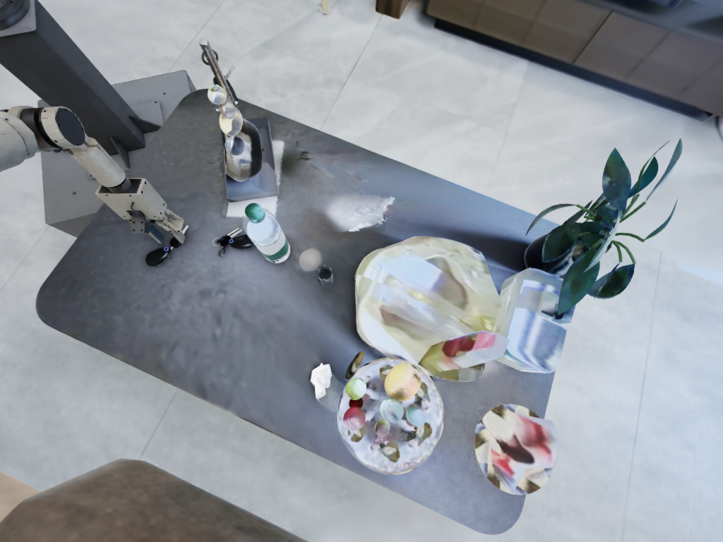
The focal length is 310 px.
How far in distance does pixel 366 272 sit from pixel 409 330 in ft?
0.524

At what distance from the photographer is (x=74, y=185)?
3.270 feet

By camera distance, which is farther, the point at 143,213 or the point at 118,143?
the point at 118,143

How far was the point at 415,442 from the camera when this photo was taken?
2.052 ft

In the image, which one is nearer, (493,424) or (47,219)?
(493,424)

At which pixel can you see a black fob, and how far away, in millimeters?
[160,254], 757 millimeters

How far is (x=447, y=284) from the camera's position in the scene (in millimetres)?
701

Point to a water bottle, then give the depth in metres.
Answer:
(263,238), 0.618 metres

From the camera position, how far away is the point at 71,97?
32.07 inches

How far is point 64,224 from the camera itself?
3.207ft

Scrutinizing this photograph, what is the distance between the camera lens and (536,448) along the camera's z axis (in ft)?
2.005

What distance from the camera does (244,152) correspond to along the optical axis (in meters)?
0.706

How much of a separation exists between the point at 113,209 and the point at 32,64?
45.7 cm

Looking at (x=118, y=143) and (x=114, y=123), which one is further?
(x=118, y=143)

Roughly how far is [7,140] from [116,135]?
2.265ft

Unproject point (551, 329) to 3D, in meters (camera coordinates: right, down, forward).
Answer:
(0.387, 0.120, 0.633)

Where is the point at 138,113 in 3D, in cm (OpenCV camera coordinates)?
(-76.8, -54.3, 107.0)

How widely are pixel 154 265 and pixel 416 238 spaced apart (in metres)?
0.633

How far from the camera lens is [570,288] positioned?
518 millimetres
